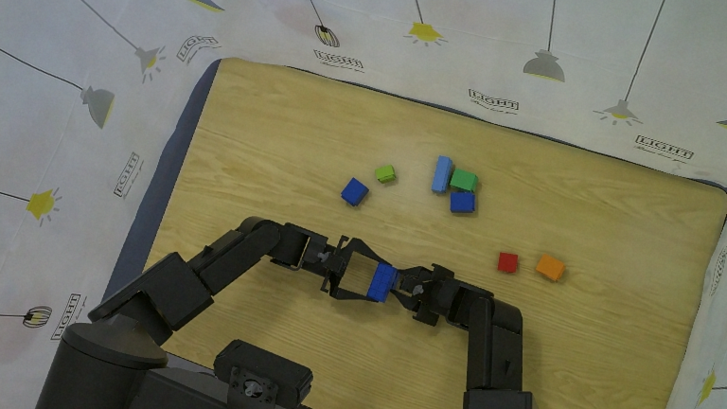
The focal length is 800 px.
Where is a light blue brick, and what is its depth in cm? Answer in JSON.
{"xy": [439, 184], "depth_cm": 143.4}
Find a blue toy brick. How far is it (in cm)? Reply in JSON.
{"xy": [380, 282], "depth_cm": 137.0}
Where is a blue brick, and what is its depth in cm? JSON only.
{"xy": [354, 191], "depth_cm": 146.2}
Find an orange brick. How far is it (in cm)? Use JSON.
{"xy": [547, 270], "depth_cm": 137.1}
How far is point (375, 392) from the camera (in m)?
1.424
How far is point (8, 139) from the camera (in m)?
1.138
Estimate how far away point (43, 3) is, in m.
1.105
